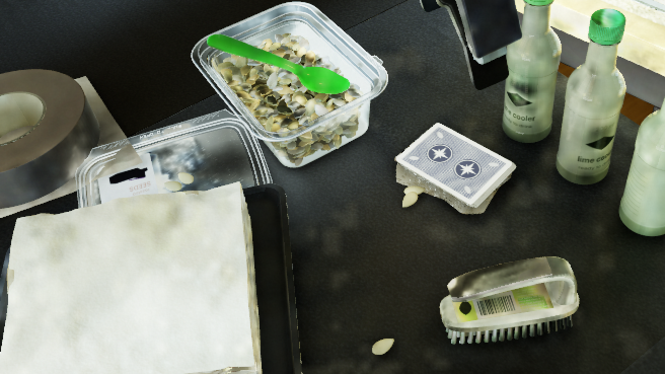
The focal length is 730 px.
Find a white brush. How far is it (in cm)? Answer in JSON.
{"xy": [539, 280], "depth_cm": 51.6}
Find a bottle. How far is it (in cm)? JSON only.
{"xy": [536, 104], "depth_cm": 65.9}
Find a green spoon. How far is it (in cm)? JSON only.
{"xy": [325, 79], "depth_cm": 70.5}
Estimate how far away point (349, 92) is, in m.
0.70
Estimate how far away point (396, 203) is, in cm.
65.7
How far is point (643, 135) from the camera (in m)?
0.55
